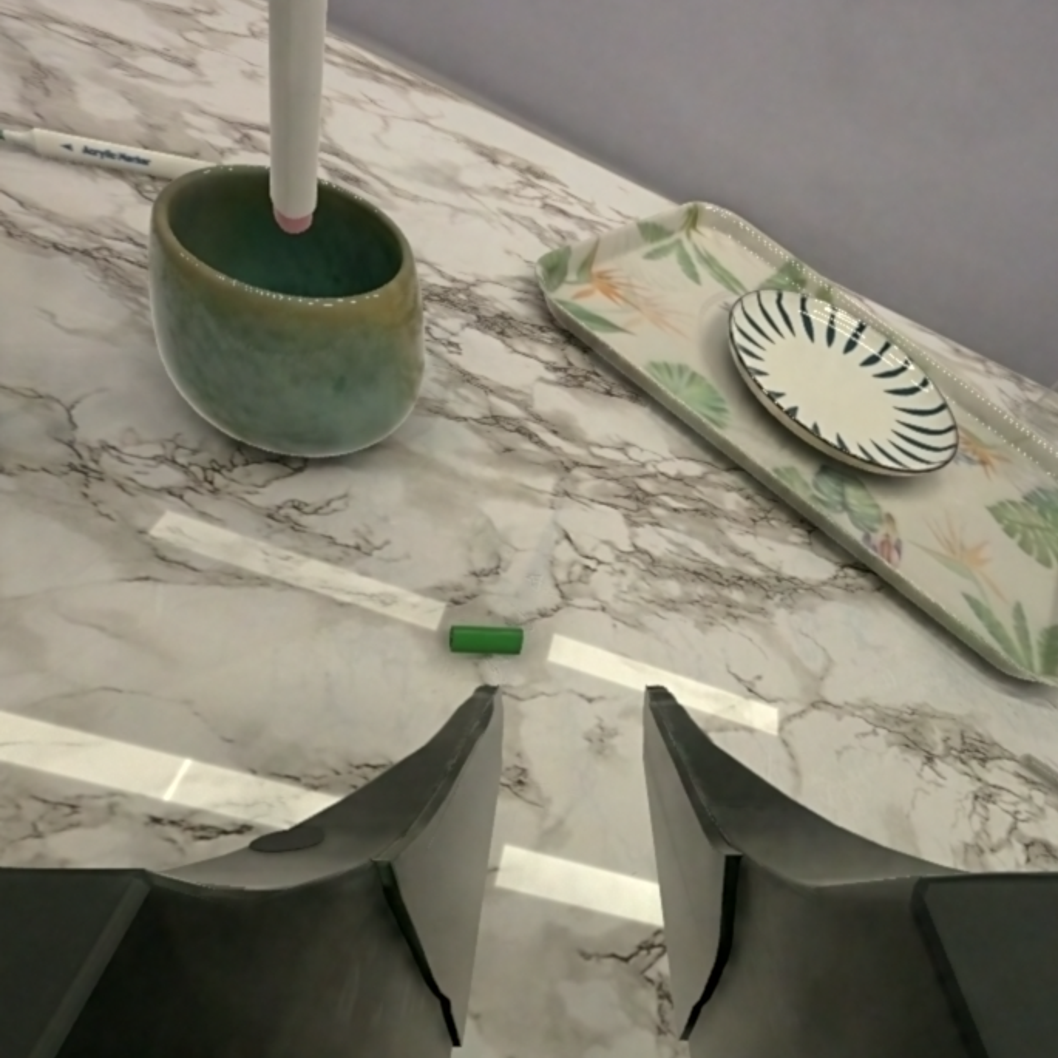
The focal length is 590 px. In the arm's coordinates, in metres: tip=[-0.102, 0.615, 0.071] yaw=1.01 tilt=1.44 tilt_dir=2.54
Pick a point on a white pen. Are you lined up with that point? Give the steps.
White pen: at (298, 108)
Going straight down, the gripper lands at: (483, 792)
Offset right in the image ≈ -0.090 m
Offset up in the image ≈ 0.128 m
Image right, in the arm's axes = (cos(yaw), sin(yaw)) = (cos(1.01), sin(1.01)) = (0.532, 0.847)
Image up, in the arm's axes = (-sin(yaw), cos(yaw)) = (-0.847, 0.532)
Move = offset right × image right + offset up × image up = -0.090 × (0.532, 0.847) + 0.128 × (-0.847, 0.532) = (-0.156, -0.008) m
Goal = tip + move = (-0.102, 0.615) + (-0.156, -0.008) = (-0.258, 0.607) m
Length of the move = √((-0.156)² + (-0.008)²) = 0.156 m
Lined up (within 0.02 m)? 0.156 ≥ 0.02, so no
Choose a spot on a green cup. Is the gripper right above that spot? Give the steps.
Green cup: at (226, 308)
Going straight down, the gripper lands at: (483, 792)
Offset right in the image ≈ -0.122 m
Offset up in the image ≈ 0.140 m
Image right, in the arm's axes = (cos(yaw), sin(yaw)) = (cos(1.01), sin(1.01)) = (0.532, 0.847)
Image up, in the arm's axes = (-sin(yaw), cos(yaw)) = (-0.847, 0.532)
Move = offset right × image right + offset up × image up = -0.122 × (0.532, 0.847) + 0.140 × (-0.847, 0.532) = (-0.183, -0.029) m
Goal = tip + move = (-0.102, 0.615) + (-0.183, -0.029) = (-0.285, 0.586) m
Length of the move = √((-0.183)² + (-0.029)²) = 0.185 m
Lined up (within 0.02 m)? 0.185 ≥ 0.02, so no
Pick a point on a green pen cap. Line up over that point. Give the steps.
Green pen cap: at (470, 643)
Going straight down, the gripper lands at: (483, 792)
Offset right in the image ≈ -0.013 m
Offset up in the image ≈ 0.059 m
Image right, in the arm's axes = (cos(yaw), sin(yaw)) = (cos(1.01), sin(1.01)) = (0.532, 0.847)
Image up, in the arm's axes = (-sin(yaw), cos(yaw)) = (-0.847, 0.532)
Move = offset right × image right + offset up × image up = -0.013 × (0.532, 0.847) + 0.059 × (-0.847, 0.532) = (-0.057, 0.020) m
Goal = tip + move = (-0.102, 0.615) + (-0.057, 0.020) = (-0.159, 0.635) m
Length of the move = √((-0.057)² + 0.020²) = 0.060 m
Lined up before moving (within 0.02 m)? 0.060 ≥ 0.02, so no
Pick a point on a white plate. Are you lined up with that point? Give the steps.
White plate: at (827, 383)
Going straight down, the gripper lands at: (483, 792)
Offset right in the image ≈ 0.239 m
Offset up in the image ≈ 0.336 m
Image right, in the arm's axes = (cos(yaw), sin(yaw)) = (cos(1.01), sin(1.01)) = (0.532, 0.847)
Image up, in the arm's axes = (-sin(yaw), cos(yaw)) = (-0.847, 0.532)
Move = offset right × image right + offset up × image up = 0.239 × (0.532, 0.847) + 0.336 × (-0.847, 0.532) = (-0.157, 0.381) m
Goal = tip + move = (-0.102, 0.615) + (-0.157, 0.381) = (-0.259, 0.996) m
Length of the move = √((-0.157)² + 0.381²) = 0.412 m
Lined up (within 0.02 m)? 0.412 ≥ 0.02, so no
